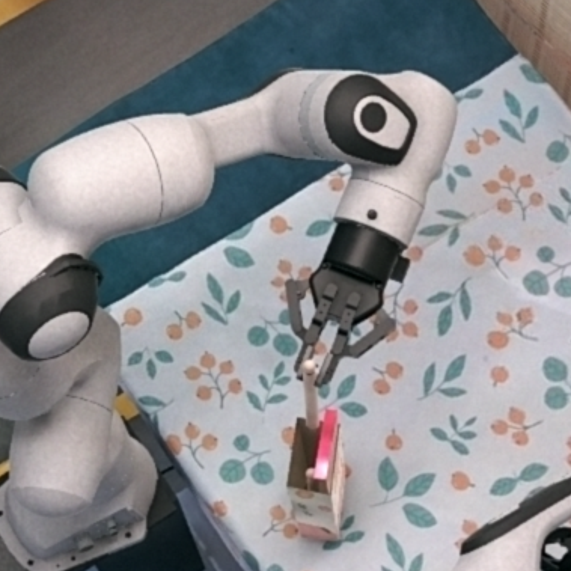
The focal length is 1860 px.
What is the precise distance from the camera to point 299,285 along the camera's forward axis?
2.02 meters

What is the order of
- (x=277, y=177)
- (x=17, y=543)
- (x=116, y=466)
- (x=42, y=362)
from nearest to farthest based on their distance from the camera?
1. (x=42, y=362)
2. (x=116, y=466)
3. (x=17, y=543)
4. (x=277, y=177)

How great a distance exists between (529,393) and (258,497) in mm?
385

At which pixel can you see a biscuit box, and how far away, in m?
(323,457), 2.167 m

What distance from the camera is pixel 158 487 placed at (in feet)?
8.01

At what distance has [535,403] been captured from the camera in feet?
8.11

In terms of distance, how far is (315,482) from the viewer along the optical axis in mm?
2226

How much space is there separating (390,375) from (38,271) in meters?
0.81

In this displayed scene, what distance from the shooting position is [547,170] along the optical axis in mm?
2591

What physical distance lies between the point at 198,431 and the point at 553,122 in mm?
658

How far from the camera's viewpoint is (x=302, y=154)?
6.637 feet

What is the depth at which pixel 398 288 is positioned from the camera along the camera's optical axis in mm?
2540

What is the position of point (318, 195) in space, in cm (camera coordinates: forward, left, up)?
(259.5, -4.6, 12.5)

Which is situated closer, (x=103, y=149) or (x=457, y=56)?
(x=103, y=149)

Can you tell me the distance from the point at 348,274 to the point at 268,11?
79.9 cm

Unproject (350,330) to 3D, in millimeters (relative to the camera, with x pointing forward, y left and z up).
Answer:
(2005, -70, -49)

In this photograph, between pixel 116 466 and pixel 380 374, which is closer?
pixel 116 466

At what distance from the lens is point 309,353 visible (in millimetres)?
1999
